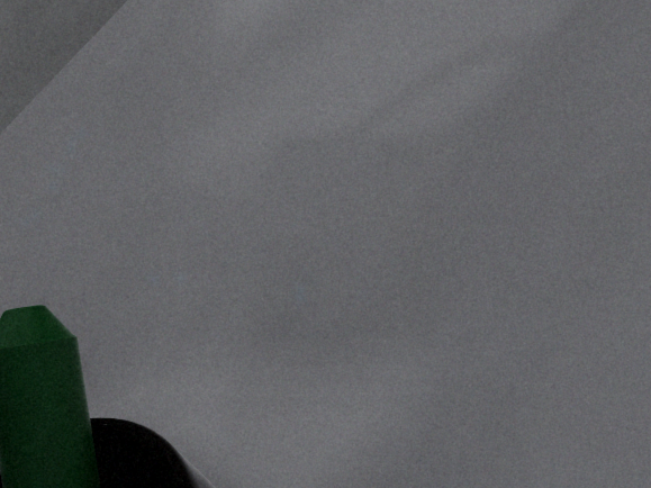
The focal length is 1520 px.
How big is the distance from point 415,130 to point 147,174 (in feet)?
0.186

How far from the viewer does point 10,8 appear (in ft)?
6.728

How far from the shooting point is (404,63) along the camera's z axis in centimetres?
25.5

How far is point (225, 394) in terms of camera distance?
22.8cm

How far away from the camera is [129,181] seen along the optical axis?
0.906 ft

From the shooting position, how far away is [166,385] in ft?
0.776

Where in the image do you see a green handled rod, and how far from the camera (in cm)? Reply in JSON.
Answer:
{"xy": [33, 439], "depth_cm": 18.4}

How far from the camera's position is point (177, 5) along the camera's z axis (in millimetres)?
306

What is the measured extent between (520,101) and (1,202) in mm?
112

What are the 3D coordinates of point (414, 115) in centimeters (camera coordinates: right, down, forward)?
(1.4, -2.1, 24.5)

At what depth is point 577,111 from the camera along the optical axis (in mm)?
226

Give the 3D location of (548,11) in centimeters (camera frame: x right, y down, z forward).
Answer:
(3.5, -3.7, 24.3)

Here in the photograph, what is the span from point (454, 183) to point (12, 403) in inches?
3.10

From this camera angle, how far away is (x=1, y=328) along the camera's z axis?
0.187m
